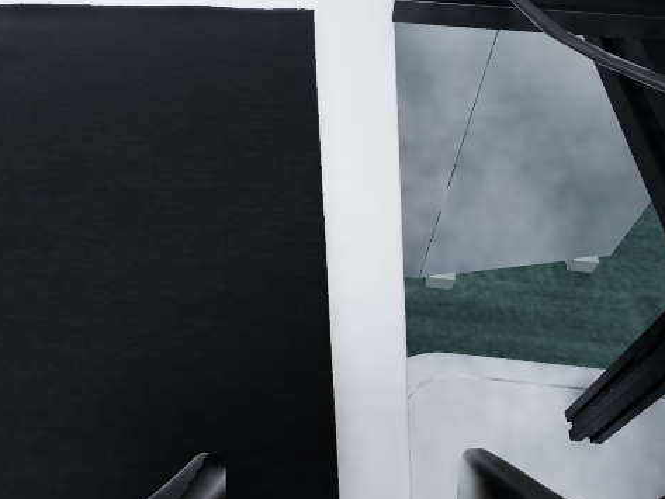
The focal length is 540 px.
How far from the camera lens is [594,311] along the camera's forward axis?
3.549ft

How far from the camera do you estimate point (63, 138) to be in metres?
0.190

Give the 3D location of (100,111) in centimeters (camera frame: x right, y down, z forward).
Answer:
(-8.8, -5.2, 20.1)

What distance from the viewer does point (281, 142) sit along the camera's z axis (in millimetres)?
195

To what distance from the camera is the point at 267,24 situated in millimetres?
246

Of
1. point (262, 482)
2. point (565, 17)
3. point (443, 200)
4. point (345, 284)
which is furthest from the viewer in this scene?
point (443, 200)

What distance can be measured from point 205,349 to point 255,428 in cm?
2.5

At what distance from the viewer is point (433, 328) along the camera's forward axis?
1.032m

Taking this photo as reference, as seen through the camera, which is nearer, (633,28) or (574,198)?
(633,28)

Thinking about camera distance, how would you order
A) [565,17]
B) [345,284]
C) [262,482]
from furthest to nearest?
1. [565,17]
2. [345,284]
3. [262,482]

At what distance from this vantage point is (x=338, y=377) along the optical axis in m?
0.141

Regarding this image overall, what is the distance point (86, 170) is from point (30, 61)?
0.253 feet

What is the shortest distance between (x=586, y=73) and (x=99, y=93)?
2.352 feet

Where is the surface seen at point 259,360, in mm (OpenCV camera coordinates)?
(-19, 29, 140)

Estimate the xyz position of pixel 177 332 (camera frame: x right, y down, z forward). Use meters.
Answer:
(-0.042, 0.022, 0.144)

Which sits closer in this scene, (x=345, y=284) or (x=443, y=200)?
(x=345, y=284)

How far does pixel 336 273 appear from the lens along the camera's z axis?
16.2cm

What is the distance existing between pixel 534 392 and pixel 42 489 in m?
0.547

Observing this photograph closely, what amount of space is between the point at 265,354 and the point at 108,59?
0.155m

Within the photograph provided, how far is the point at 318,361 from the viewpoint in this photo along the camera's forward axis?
14.1 centimetres

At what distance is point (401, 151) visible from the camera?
82.2 cm

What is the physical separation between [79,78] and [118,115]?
0.032m

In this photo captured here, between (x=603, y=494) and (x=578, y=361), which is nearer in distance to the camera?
(x=603, y=494)
